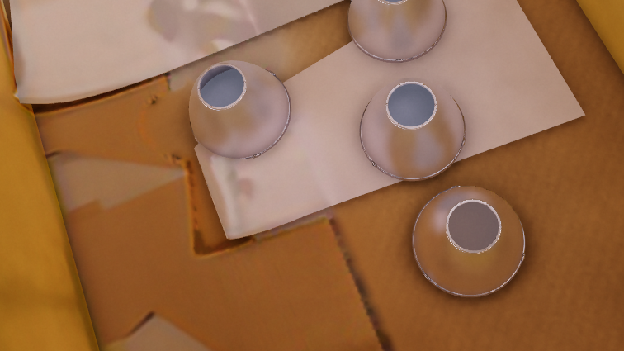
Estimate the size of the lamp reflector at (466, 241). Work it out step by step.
Actual size: about 6.9 cm
Edge pixels: (412, 241), (525, 241)
Size in pixels = 525 - 412 = 113 px
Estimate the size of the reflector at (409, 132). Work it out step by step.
Actual size: about 6.8 cm
Edge pixels: (375, 167), (448, 94)
Size in pixels = sqrt((448 - 375)^2 + (167 - 94)^2) = 103 px
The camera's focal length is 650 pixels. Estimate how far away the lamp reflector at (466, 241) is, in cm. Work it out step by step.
Depth = focal length * actual size / size in pixels = 650 * 6.9 / 113 = 39.7 cm
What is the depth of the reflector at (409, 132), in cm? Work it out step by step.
Depth = focal length * actual size / size in pixels = 650 * 6.8 / 103 = 42.9 cm
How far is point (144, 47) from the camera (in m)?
0.47
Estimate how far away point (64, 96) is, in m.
0.46
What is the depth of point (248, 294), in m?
0.41
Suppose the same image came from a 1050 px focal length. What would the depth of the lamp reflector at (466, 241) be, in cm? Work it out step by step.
Depth = focal length * actual size / size in pixels = 1050 * 6.9 / 113 = 64.1 cm
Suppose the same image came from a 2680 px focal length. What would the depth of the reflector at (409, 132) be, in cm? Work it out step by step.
Depth = focal length * actual size / size in pixels = 2680 * 6.8 / 103 = 176.9 cm
